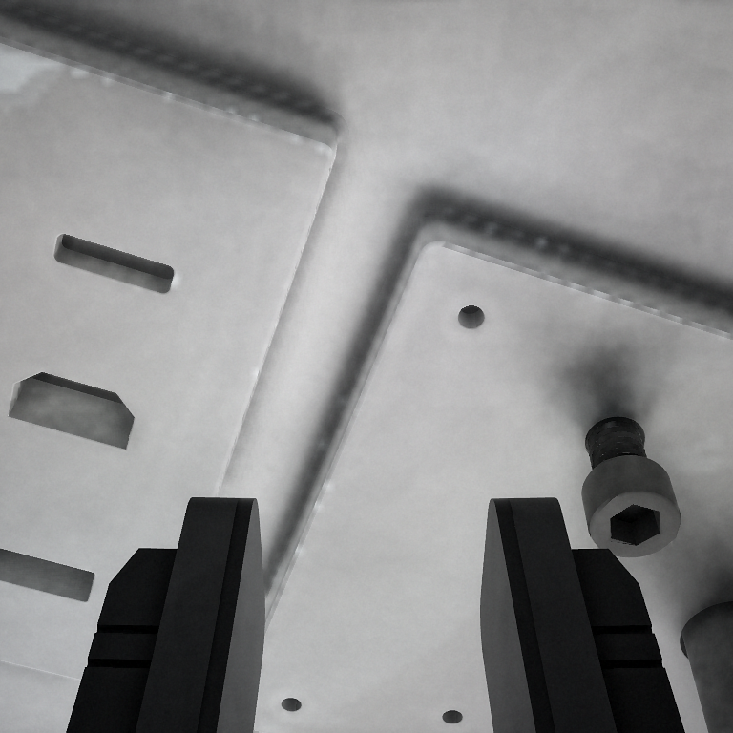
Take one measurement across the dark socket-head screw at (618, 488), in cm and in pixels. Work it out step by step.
Real span ≈ 1.3 cm
Edges: (582, 500), (668, 474)
Apparent span = √((668 - 582)² + (500 - 474)²) = 90 px
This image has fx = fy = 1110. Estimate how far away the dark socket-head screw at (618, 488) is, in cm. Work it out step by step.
Depth = focal length · real span / apparent span = 1110 · 1.3 / 90 = 16.0 cm
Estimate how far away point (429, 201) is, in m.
0.158
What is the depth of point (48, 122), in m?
0.145
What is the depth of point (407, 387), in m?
0.166
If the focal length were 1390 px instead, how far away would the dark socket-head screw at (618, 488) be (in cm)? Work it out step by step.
Depth = focal length · real span / apparent span = 1390 · 1.3 / 90 = 20.1 cm
